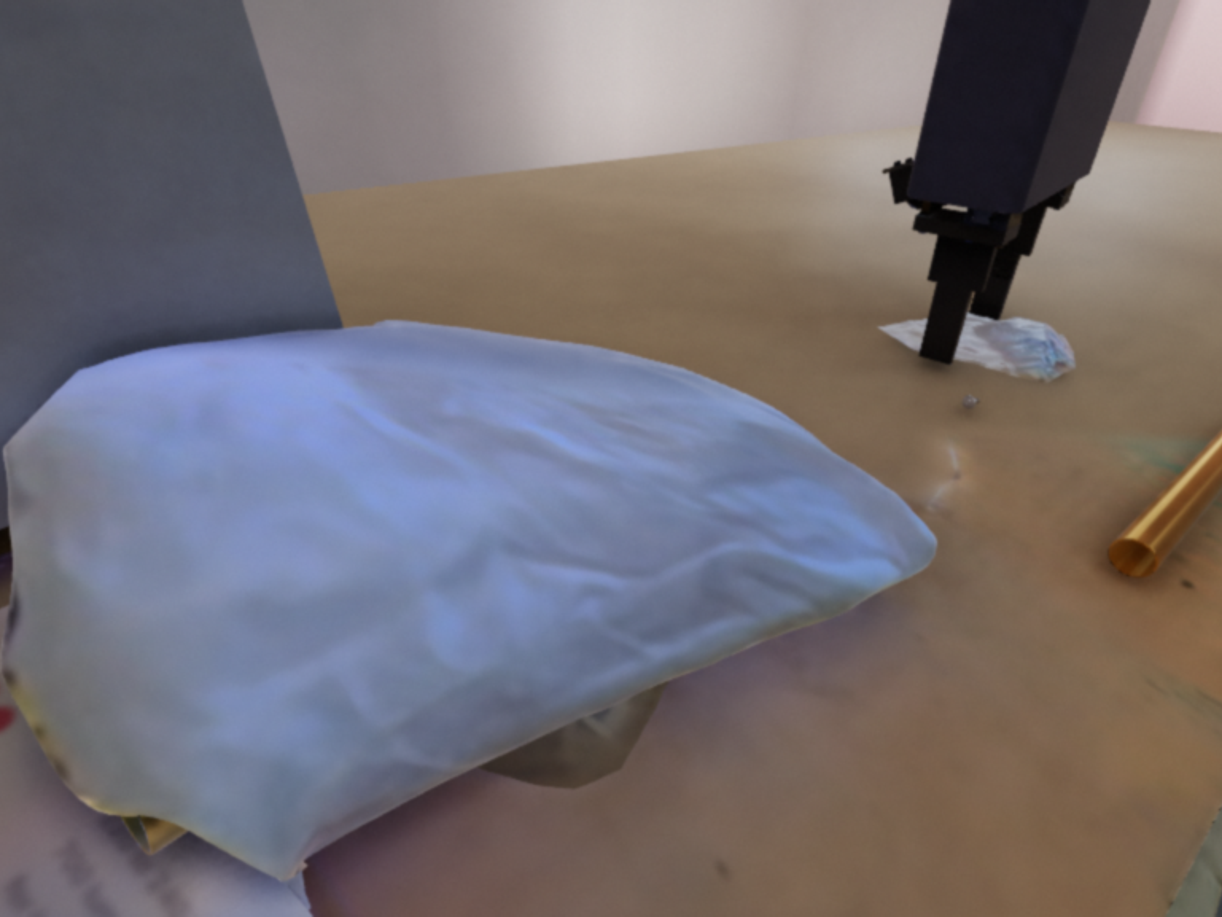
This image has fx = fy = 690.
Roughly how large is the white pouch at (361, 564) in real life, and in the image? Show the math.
Physical size ~ 17.6 cm
Endpoints: (23, 716), (744, 393)
Apparent size = sqrt((744 - 23)**2 + (716 - 393)**2) = 790 px
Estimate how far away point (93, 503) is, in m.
0.11
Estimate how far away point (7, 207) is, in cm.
16.8
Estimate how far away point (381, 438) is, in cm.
14.6
